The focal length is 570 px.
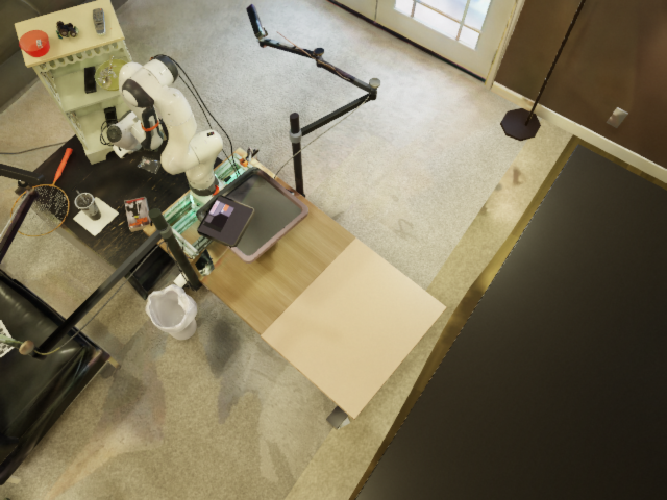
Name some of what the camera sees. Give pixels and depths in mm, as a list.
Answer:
- red bowl (26, 39): 2403 mm
- waste bin (172, 309): 3073 mm
- orange badminton racket (58, 170): 3008 mm
- white paper napkin (90, 226): 2896 mm
- yellow-green bowl (103, 65): 2802 mm

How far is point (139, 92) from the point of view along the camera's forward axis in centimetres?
196.3

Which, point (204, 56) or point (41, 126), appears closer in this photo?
point (41, 126)

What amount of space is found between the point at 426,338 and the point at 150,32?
111.15 inches

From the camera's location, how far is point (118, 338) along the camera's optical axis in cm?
309.9

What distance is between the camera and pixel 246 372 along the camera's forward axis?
3.028 meters

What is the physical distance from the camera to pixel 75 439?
9.445ft

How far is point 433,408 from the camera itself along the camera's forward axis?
2.054 m

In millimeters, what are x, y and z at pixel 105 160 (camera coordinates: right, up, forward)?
(-1231, 482, 3067)

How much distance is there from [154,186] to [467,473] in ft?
6.798

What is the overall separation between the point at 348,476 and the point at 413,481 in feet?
3.038

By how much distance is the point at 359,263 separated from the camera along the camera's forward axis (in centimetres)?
249.6

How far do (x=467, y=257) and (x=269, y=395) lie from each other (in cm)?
136.4

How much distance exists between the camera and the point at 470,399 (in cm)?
207.0

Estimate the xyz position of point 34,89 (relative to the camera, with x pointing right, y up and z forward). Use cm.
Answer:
(-197.2, 106.3, 374.6)

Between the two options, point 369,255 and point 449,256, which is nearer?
point 369,255

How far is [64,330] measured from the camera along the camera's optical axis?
1.846 meters

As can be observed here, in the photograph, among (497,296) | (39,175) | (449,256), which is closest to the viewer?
(39,175)
